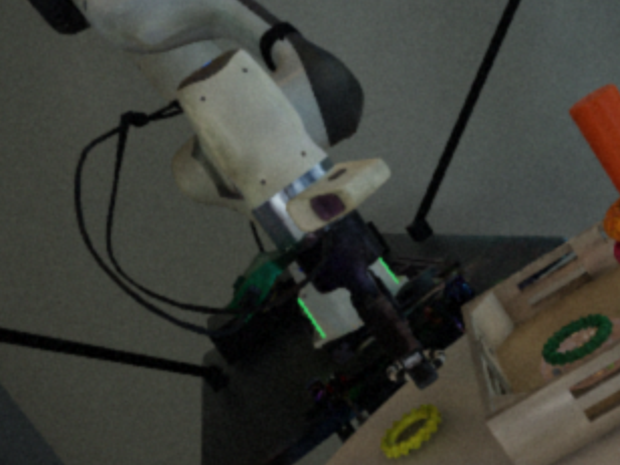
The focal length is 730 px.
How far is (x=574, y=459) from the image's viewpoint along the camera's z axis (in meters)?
0.51

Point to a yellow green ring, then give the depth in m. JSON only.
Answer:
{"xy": [411, 417], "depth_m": 0.730}

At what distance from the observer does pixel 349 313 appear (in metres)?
1.12

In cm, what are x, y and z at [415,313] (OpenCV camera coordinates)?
(16.4, 12.4, 112.1)

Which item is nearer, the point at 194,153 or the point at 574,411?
the point at 574,411

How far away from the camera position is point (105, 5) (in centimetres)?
79.5

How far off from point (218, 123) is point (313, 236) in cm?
12.8

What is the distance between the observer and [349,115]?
0.74 meters

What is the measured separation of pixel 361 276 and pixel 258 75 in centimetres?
20.0

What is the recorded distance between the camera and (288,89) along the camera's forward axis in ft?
2.38

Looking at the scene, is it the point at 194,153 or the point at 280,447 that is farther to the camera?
the point at 280,447

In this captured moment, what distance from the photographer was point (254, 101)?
63.5 centimetres

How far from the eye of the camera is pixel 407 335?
63.4 cm

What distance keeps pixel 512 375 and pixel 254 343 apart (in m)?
1.13

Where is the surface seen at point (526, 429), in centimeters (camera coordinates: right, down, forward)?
(15.6, 14.2, 51.6)

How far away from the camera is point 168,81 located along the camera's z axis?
1.07m

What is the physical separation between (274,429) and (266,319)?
0.68m
